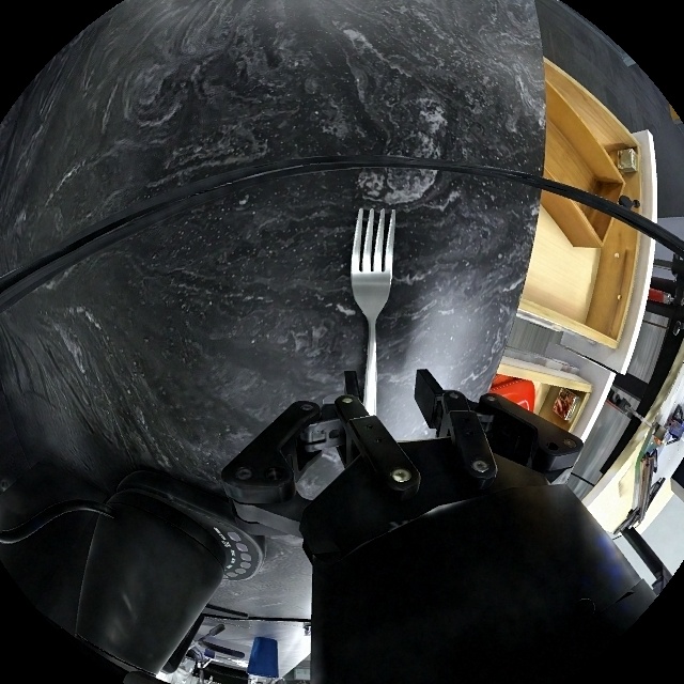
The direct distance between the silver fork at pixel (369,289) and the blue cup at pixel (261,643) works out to 83.2 cm.
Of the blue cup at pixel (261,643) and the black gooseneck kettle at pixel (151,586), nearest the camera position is the black gooseneck kettle.
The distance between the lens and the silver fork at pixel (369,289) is 17.5 cm.
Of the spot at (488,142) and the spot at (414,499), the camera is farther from the spot at (488,142).
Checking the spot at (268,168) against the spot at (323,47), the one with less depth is the spot at (268,168).
